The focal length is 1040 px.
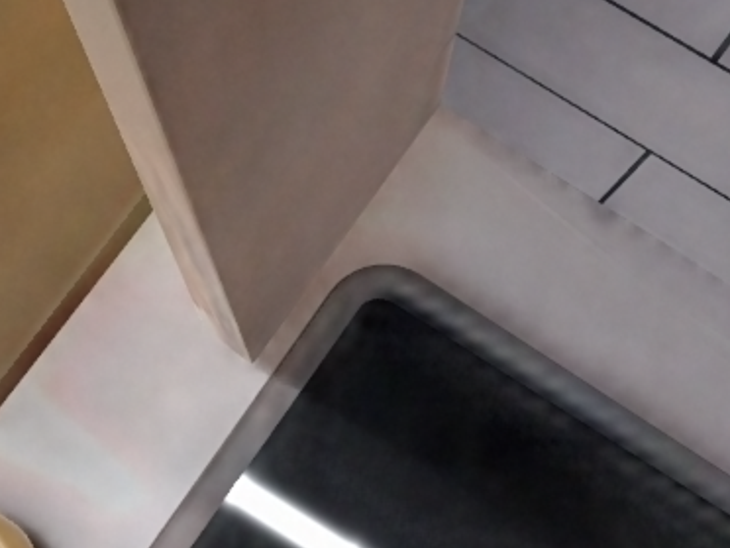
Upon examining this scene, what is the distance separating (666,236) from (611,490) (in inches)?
2.30

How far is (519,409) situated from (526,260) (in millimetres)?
35

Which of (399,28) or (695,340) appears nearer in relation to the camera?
(399,28)

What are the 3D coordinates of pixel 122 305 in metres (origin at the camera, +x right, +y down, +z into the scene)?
(-0.054, 0.007, 0.231)

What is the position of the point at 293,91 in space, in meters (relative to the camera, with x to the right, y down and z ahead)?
(-0.009, -0.024, 0.137)

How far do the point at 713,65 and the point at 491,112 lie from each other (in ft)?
0.223

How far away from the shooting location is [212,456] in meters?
0.223

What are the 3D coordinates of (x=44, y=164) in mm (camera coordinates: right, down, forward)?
(-58, -20, 185)

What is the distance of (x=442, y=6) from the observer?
0.616 feet

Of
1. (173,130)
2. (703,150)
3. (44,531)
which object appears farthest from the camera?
(44,531)

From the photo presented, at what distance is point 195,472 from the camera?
222 millimetres

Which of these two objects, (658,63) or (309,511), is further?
(309,511)

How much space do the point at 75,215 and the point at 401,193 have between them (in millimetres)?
74

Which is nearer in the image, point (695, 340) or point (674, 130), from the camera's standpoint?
point (674, 130)

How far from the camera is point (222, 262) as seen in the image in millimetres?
154

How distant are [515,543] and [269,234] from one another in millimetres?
90

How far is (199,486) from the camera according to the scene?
0.218 m

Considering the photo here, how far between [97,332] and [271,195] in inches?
3.47

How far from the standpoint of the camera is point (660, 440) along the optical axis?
0.223 meters

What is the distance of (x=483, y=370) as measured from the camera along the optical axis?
226 mm

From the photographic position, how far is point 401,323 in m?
0.228

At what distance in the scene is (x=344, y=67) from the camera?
6.05 inches

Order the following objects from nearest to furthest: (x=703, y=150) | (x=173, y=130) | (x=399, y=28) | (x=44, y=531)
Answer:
(x=173, y=130), (x=399, y=28), (x=703, y=150), (x=44, y=531)
